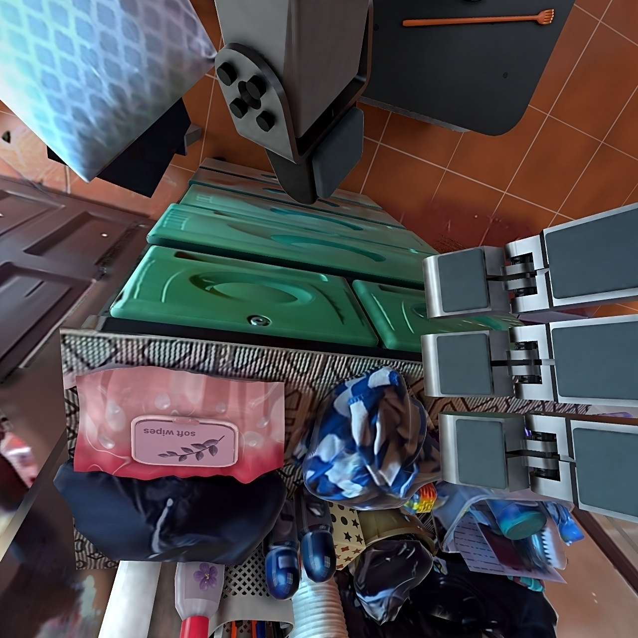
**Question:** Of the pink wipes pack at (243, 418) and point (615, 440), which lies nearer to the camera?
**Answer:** point (615, 440)

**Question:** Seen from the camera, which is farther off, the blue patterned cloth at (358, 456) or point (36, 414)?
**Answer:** point (36, 414)

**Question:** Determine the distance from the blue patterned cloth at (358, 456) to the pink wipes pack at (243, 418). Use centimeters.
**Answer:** 12.2 cm

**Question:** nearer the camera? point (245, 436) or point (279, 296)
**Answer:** point (245, 436)

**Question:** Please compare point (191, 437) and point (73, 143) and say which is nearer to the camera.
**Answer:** point (191, 437)

